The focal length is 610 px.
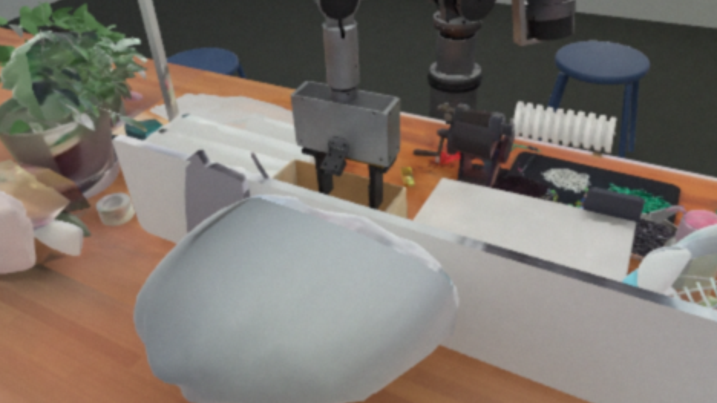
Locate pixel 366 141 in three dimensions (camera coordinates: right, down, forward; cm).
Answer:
(1.1, -7.9, 79.9)

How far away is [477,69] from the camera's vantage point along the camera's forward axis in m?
1.627

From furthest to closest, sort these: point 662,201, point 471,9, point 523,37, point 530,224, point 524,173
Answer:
point 471,9
point 524,173
point 662,201
point 530,224
point 523,37

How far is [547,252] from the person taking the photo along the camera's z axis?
0.872 metres

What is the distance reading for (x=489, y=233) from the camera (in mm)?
906

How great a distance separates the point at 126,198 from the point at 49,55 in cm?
29.4

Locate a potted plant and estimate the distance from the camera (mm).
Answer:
(46, 132), 1062 mm

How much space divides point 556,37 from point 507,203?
273 mm

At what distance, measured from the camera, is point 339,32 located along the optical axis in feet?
2.367

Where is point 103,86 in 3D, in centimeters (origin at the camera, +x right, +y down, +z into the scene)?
(-45.9, -20.6, 105.9)

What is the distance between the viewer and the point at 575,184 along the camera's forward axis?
1171 millimetres

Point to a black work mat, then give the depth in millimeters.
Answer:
(535,170), 1216 millimeters

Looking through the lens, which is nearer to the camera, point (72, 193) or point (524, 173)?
point (72, 193)

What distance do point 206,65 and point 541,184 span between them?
1.584 metres

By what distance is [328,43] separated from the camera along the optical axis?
2.414 ft

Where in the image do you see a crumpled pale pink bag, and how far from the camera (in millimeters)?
[11,250], 954 millimeters

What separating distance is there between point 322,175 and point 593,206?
1.340ft

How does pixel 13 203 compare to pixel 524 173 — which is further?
pixel 524 173

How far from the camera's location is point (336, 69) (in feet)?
2.470

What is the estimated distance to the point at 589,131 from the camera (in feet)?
3.275
